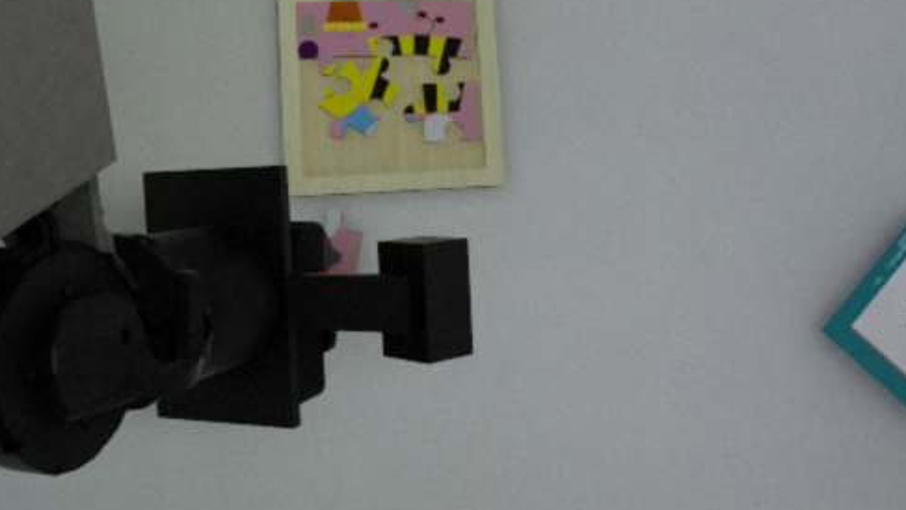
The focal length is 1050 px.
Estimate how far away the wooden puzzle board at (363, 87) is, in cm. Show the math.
Actual size ≈ 10.8 cm
Opposite edges: (281, 92), (498, 81)
Size in the image = sqrt((498 - 281)^2 + (92 - 81)^2) = 217 px
Distance from the camera = focal length * actual size / size in the image = 1050 * 10.8 / 217 = 52.3 cm
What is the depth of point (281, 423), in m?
0.41
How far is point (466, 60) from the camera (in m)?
0.52
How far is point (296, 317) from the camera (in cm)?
38.4
